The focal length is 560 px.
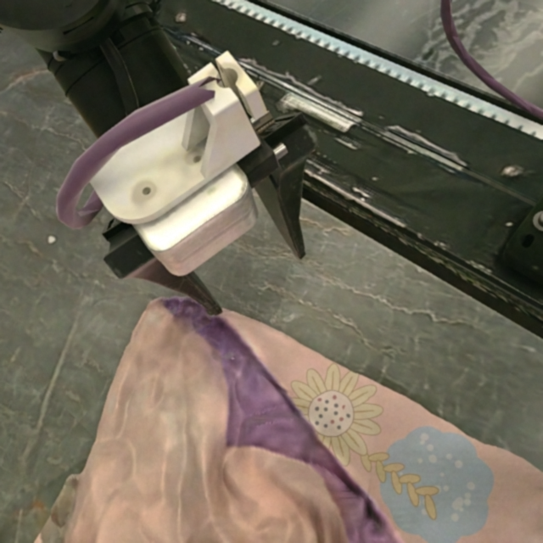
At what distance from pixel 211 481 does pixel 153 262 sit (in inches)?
6.98

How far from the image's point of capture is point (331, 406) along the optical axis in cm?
37.0

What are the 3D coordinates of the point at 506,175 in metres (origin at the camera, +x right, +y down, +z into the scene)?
(0.175, -0.072, 0.416)

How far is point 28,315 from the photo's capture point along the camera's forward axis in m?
0.463

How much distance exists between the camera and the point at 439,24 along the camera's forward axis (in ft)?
1.611

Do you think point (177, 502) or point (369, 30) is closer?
point (177, 502)

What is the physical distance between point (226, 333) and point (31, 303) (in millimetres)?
177

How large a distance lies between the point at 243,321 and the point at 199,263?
0.690ft

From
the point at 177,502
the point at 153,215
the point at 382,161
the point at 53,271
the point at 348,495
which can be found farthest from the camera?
the point at 53,271

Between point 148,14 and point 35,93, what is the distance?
0.362 metres

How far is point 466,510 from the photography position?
305 mm

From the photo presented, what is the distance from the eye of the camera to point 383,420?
0.357 m

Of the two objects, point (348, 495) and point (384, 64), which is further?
point (384, 64)

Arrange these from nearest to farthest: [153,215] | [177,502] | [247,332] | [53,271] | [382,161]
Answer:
[153,215] → [177,502] → [247,332] → [382,161] → [53,271]

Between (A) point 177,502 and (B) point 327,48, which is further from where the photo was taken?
(B) point 327,48

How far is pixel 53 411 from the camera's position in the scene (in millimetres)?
422

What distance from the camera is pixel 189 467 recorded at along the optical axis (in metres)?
0.377

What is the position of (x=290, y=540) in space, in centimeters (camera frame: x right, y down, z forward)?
(1.2, 16.4, 34.2)

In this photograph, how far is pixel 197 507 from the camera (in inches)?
14.32

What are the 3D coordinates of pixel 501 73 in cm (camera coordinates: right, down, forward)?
(18.8, -16.1, 45.6)

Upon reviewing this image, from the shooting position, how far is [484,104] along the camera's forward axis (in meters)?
0.450

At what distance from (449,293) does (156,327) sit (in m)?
0.217

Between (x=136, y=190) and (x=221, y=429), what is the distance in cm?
23.5
